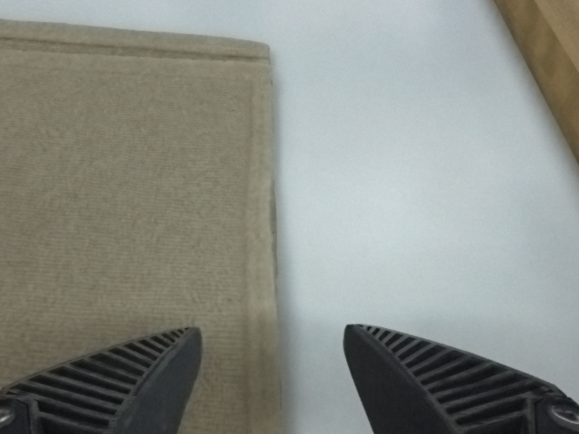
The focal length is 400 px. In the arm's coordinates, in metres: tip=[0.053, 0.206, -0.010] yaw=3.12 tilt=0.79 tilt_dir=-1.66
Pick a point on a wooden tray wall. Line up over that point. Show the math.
Wooden tray wall: at (558, 51)
Where the gripper would land: (265, 361)
Offset right in the picture ≈ 0.181 m
Offset up in the picture ≈ 0.193 m
Picture right, in the arm's axes = (cos(yaw), sin(yaw)) = (cos(3.12), sin(3.12)) = (-1.000, 0.022)
Picture up, in the arm's axes = (-sin(yaw), cos(yaw)) = (-0.022, -1.000)
Move = offset right · picture right + offset up · picture up = 0.181 · (-1.000, 0.022) + 0.193 · (-0.022, -1.000) = (-0.185, -0.189) m
Target = tip + move = (0.053, 0.206) + (-0.185, -0.189) = (-0.132, 0.017) m
Length of the move = √((-0.185)² + (-0.189)²) = 0.264 m
Lined up before moving (within 0.02 m)? 0.264 ≥ 0.02, so no
